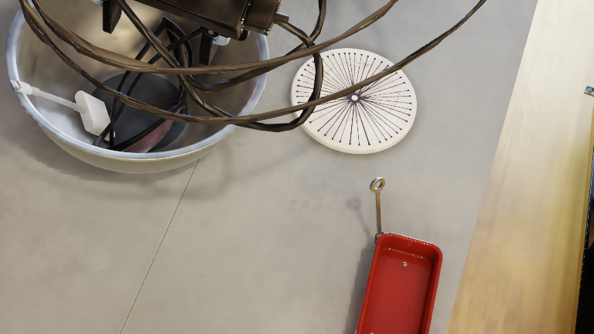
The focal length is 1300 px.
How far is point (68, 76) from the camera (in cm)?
103.4
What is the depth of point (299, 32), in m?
0.777
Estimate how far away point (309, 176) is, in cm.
102.5
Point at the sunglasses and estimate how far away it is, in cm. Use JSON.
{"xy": [157, 134], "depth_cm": 99.2}
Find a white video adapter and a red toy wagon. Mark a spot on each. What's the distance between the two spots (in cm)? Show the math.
White video adapter: pixel (92, 120), depth ≈ 99.6 cm
Red toy wagon: pixel (395, 257), depth ≈ 96.1 cm
Offset across the image ≈ 25.1 cm
Depth offset = 99.6 − 96.1 = 3.5 cm
Distance = √(offset across the image² + depth offset²) = √(25.1² + 3.5²) = 25.3 cm
